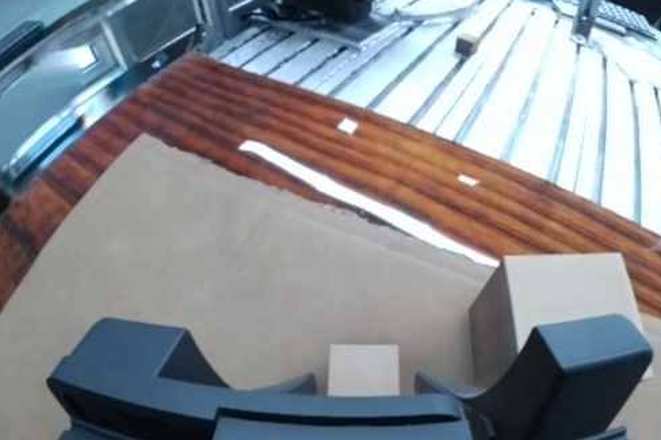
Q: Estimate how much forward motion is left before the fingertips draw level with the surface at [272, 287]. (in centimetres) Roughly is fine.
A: 5 centimetres
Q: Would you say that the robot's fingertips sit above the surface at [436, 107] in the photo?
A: no
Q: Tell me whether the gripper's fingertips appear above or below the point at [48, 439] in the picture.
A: above
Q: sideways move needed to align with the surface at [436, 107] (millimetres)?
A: right by 63 millimetres
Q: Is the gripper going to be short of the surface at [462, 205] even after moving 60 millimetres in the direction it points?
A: yes
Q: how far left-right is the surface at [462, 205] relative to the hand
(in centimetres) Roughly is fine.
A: right by 7 centimetres
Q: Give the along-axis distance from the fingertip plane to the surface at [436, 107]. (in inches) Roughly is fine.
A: 8 inches
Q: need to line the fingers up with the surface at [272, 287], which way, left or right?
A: left
